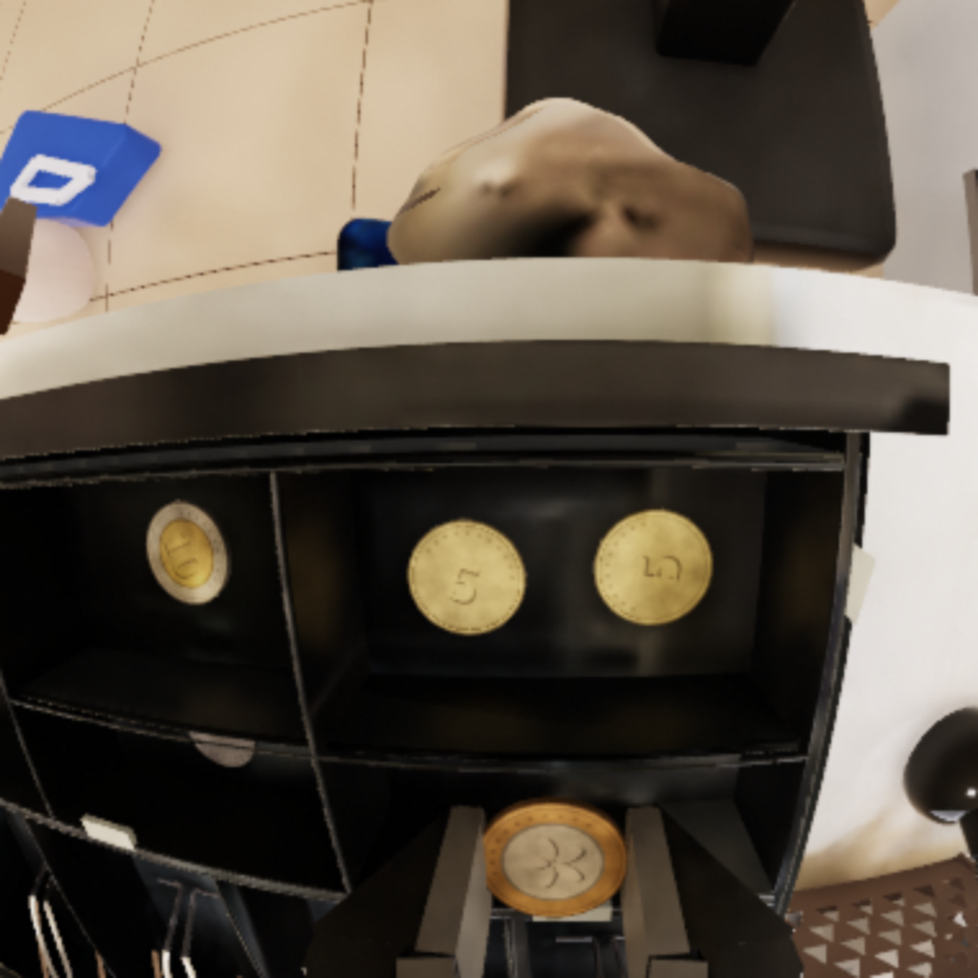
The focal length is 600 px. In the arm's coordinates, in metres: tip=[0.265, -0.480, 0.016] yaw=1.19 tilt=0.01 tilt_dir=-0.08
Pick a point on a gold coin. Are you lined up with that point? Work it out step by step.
Gold coin: at (461, 598)
Spot straight below the gripper: (557, 756)
Gap right in the picture ≈ -0.022 m
Gap up in the picture ≈ 0.043 m
Picture right, in the arm's axes = (cos(yaw), sin(yaw)) = (cos(1.19), sin(1.19)) = (0.372, 0.928)
Picture up, in the arm's axes = (-sin(yaw), cos(yaw)) = (-0.928, 0.372)
Move = gap right * picture right + gap up * picture up = -0.022 * (0.372, 0.928) + 0.043 * (-0.928, 0.372) = (-0.048, -0.004) m
Goal = tip + move = (0.265, -0.480) + (-0.048, -0.004) = (0.217, -0.484) m
Distance to move = sqrt((-0.048)^2 + (-0.004)^2) = 0.048 m
Lined up (within 0.02 m)? 0.048 >= 0.02, so no
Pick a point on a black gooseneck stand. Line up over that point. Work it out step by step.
Black gooseneck stand: at (956, 757)
Spot straight below the gripper: (557, 756)
Gap right in the picture ≈ 0.136 m
Gap up in the picture ≈ -0.024 m
Picture right, in the arm's axes = (cos(yaw), sin(yaw)) = (cos(1.19), sin(1.19)) = (0.372, 0.928)
Picture up, in the arm's axes = (-sin(yaw), cos(yaw)) = (-0.928, 0.372)
Move = gap right * picture right + gap up * picture up = 0.136 * (0.372, 0.928) + (-0.024) * (-0.928, 0.372) = (0.073, 0.117) m
Goal = tip + move = (0.265, -0.480) + (0.073, 0.117) = (0.338, -0.363) m
Distance to move = sqrt(0.073^2 + 0.117^2) = 0.138 m
Lined up before moving (within 0.02 m)? 0.138 >= 0.02, so no
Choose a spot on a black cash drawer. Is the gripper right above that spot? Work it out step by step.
Black cash drawer: at (42, 745)
Spot straight below the gripper: (557, 756)
Gap right in the picture ≈ -0.142 m
Gap up in the picture ≈ 0.004 m
Picture right, in the arm's axes = (cos(yaw), sin(yaw)) = (cos(1.19), sin(1.19)) = (0.372, 0.928)
Picture up, in the arm's axes = (-sin(yaw), cos(yaw)) = (-0.928, 0.372)
Move = gap right * picture right + gap up * picture up = -0.142 * (0.372, 0.928) + 0.004 * (-0.928, 0.372) = (-0.057, -0.130) m
Goal = tip + move = (0.265, -0.480) + (-0.057, -0.130) = (0.208, -0.610) m
Distance to move = sqrt((-0.057)^2 + (-0.130)^2) = 0.142 m
Lined up (within 0.02 m)? 0.142 >= 0.02, so no
